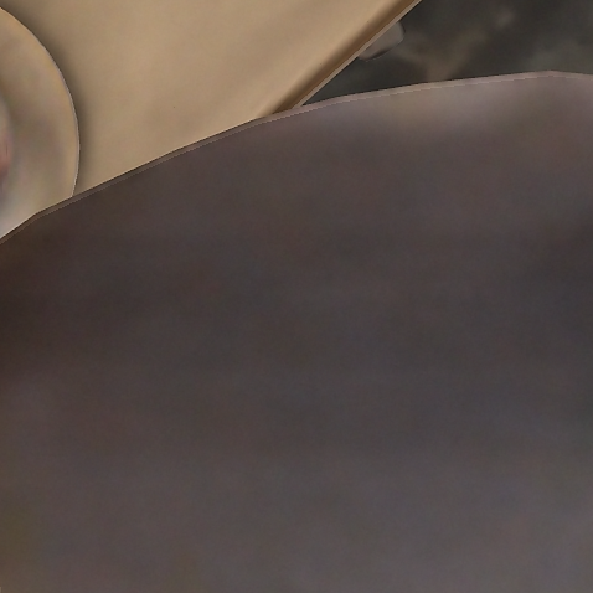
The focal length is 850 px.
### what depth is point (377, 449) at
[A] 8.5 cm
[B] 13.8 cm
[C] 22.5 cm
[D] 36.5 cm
[A]

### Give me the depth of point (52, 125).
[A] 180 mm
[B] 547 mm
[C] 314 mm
[C]

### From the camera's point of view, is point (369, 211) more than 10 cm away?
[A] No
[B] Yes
[A]

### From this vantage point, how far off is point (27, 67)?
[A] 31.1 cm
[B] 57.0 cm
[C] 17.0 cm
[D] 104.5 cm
[A]

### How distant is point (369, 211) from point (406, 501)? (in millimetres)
30 mm

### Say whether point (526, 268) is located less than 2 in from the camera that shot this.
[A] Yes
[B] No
[B]

